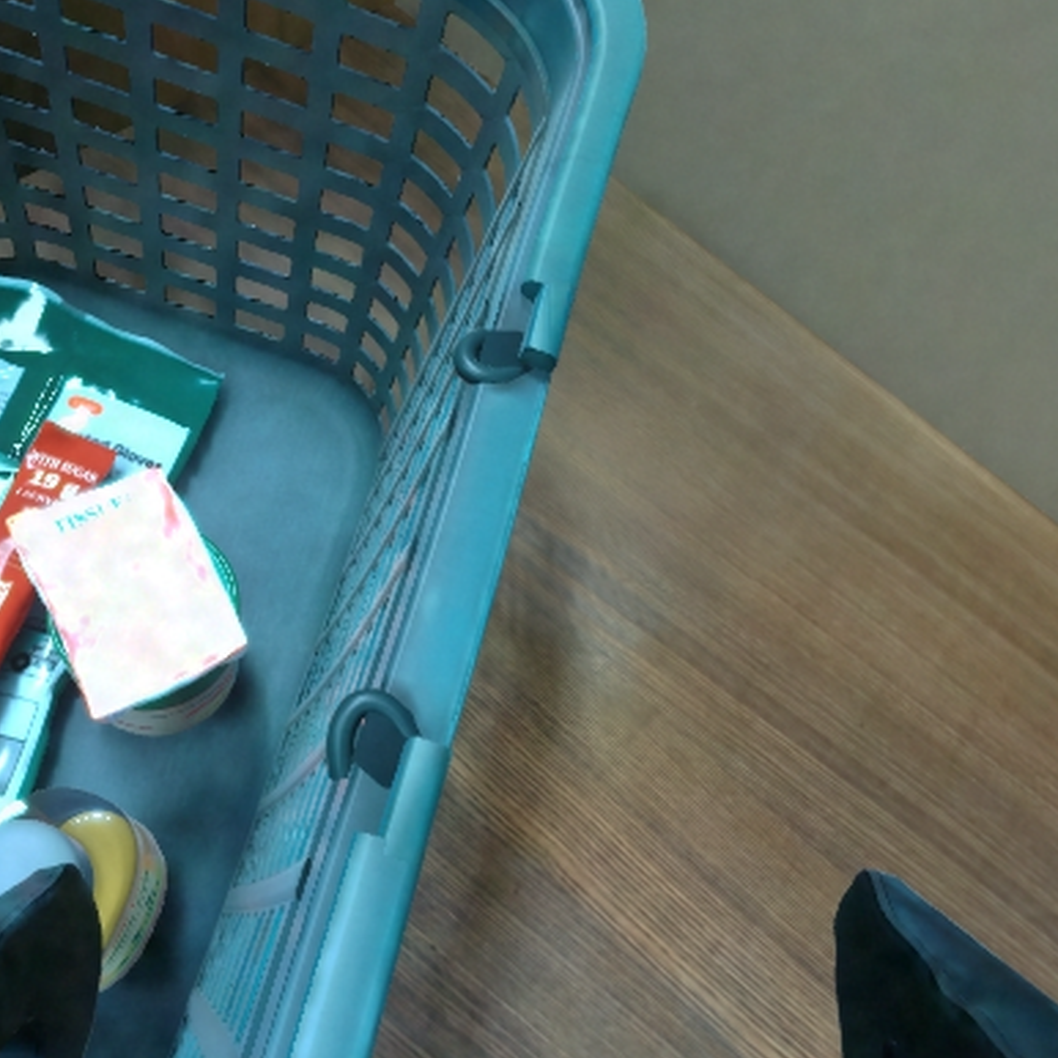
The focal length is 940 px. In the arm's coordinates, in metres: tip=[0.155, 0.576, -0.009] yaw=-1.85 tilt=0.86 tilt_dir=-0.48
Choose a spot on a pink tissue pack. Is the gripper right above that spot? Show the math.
Pink tissue pack: pixel (102, 579)
Spot straight below the gripper: (381, 927)
Gap right in the image: about -0.080 m
Gap up in the image: about 0.106 m
Image right, in the arm's axes = (cos(yaw), sin(yaw)) = (cos(-1.85), sin(-1.85)) = (-0.276, -0.961)
Image up, in the arm's axes = (-sin(yaw), cos(yaw)) = (0.961, -0.276)
Move = gap right * image right + gap up * image up = -0.080 * (-0.276, -0.961) + 0.106 * (0.961, -0.276) = (0.124, 0.048) m
Target = tip + move = (0.155, 0.576) + (0.124, 0.048) = (0.279, 0.624) m
Length of the move = sqrt(0.124^2 + 0.048^2) = 0.133 m
Lined up (within 0.02 m)? 0.133 >= 0.02, so no
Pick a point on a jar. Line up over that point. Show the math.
Jar: pixel (204, 700)
Spot straight below the gripper: (381, 927)
Gap right in the image: about -0.047 m
Gap up in the image: about 0.084 m
Image right, in the arm's axes = (cos(yaw), sin(yaw)) = (cos(-1.85), sin(-1.85)) = (-0.276, -0.961)
Image up, in the arm's axes = (-sin(yaw), cos(yaw)) = (0.961, -0.276)
Move = gap right * image right + gap up * image up = -0.047 * (-0.276, -0.961) + 0.084 * (0.961, -0.276) = (0.094, 0.022) m
Target = tip + move = (0.155, 0.576) + (0.094, 0.022) = (0.249, 0.598) m
Length of the move = sqrt(0.094^2 + 0.022^2) = 0.097 m
Already lined up (within 0.02 m)? 0.097 >= 0.02, so no
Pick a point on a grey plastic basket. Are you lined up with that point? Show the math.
Grey plastic basket: pixel (275, 461)
Spot straight below the gripper: (381, 927)
Gap right in the image: about -0.032 m
Gap up in the image: about 0.216 m
Image right, in the arm's axes = (cos(yaw), sin(yaw)) = (cos(-1.85), sin(-1.85)) = (-0.276, -0.961)
Image up, in the arm's axes = (-sin(yaw), cos(yaw)) = (0.961, -0.276)
Move = gap right * image right + gap up * image up = -0.032 * (-0.276, -0.961) + 0.216 * (0.961, -0.276) = (0.216, -0.029) m
Target = tip + move = (0.155, 0.576) + (0.216, -0.029) = (0.371, 0.547) m
Length of the move = sqrt(0.216^2 + (-0.029)^2) = 0.218 m
Lined up (within 0.02 m)? 0.218 >= 0.02, so no
